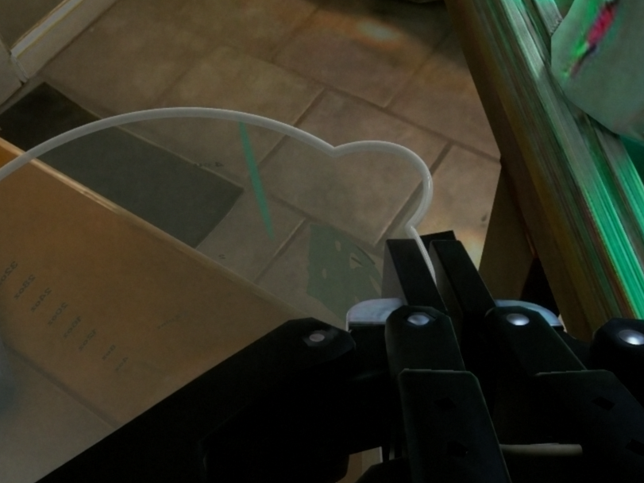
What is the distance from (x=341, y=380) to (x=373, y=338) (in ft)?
0.048

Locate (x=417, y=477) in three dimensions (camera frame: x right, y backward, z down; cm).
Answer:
(1.1, -8.3, 2.7)

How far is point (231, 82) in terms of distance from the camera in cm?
162.9

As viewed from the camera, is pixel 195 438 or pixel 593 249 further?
pixel 593 249

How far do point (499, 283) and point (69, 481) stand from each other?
64.9 cm

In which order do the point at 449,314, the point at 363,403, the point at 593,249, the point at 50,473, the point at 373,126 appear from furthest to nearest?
the point at 373,126
the point at 593,249
the point at 449,314
the point at 363,403
the point at 50,473

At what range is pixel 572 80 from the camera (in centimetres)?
44.7

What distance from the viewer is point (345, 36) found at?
1674 millimetres

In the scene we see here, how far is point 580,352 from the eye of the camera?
0.126m

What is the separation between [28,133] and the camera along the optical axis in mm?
1590

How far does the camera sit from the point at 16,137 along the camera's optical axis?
158.8 centimetres

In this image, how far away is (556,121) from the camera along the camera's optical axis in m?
0.451

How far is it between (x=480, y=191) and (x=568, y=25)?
97.7cm

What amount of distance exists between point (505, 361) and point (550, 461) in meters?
0.023

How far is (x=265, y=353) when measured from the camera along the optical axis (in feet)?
0.372

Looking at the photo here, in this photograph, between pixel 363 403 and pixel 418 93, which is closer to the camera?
pixel 363 403

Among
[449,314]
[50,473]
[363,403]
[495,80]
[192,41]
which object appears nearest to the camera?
[50,473]

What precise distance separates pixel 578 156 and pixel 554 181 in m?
0.032

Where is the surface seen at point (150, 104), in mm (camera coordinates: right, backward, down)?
(-388, -1615, -310)

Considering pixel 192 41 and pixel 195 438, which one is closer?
pixel 195 438

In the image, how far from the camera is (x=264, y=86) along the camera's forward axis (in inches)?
63.53

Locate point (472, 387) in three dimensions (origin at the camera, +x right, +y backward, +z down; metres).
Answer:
(0.021, -0.099, 0.020)

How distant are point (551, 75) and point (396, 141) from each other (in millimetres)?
1032
